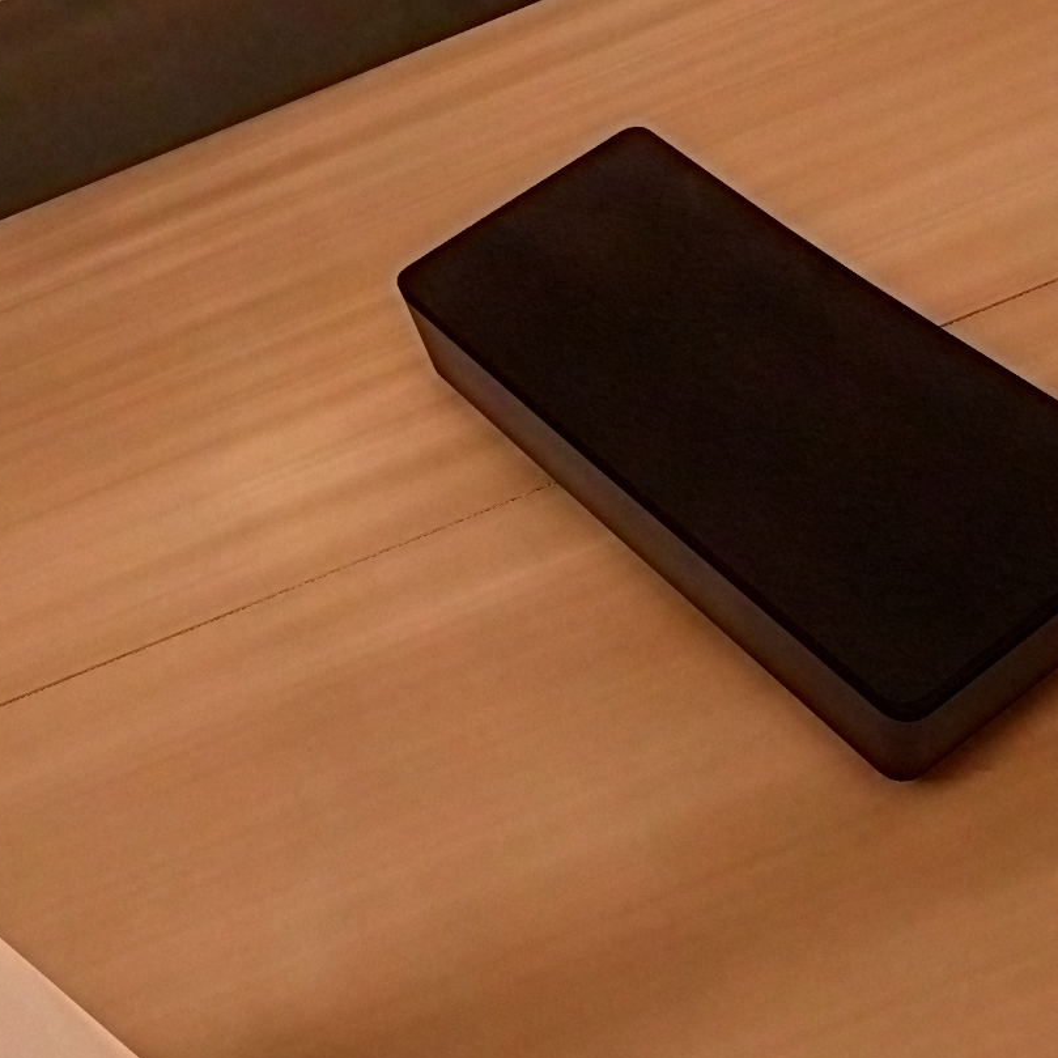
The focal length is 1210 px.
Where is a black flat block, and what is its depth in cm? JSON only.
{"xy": [757, 447], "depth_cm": 18.4}
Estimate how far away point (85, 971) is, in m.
0.191
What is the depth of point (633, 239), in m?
0.215
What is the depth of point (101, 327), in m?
0.279
